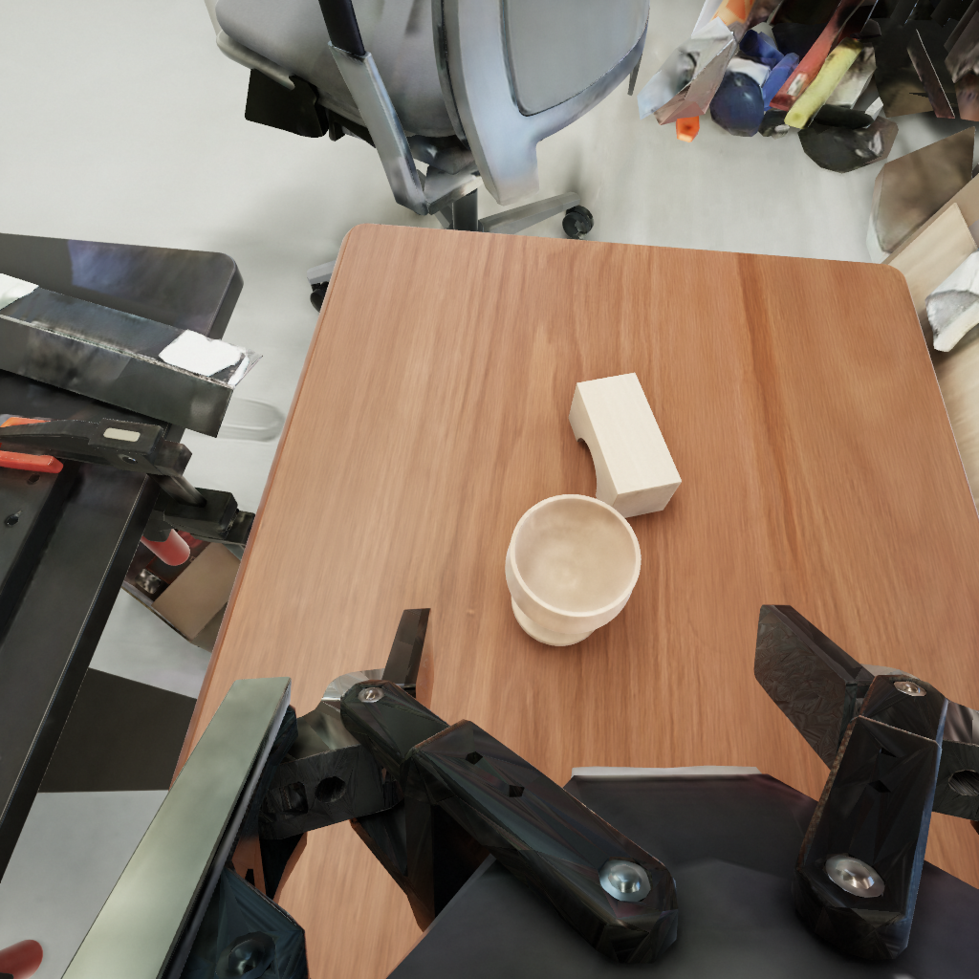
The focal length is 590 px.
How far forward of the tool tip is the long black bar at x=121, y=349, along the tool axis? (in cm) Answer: 21.2 centimetres
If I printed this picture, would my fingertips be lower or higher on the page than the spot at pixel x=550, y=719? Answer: Higher
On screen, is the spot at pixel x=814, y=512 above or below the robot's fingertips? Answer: Above
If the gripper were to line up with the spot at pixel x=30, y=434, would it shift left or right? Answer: Left
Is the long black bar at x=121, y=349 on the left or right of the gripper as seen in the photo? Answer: Left
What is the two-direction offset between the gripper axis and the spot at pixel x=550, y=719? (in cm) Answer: Left 0.2 centimetres and down 7.0 centimetres
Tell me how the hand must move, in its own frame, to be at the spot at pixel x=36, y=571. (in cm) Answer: Left 26.3 centimetres, down 3.9 centimetres and forward 13.7 centimetres
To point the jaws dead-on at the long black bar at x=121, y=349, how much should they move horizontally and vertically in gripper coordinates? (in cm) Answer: Left 24.7 centimetres and up 7.3 centimetres
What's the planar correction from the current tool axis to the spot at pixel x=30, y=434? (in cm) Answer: Left 26.4 centimetres and up 3.1 centimetres
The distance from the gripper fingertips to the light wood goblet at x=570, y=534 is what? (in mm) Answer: 66 millimetres
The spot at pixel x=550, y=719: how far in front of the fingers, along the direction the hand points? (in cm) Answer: 5.3 centimetres
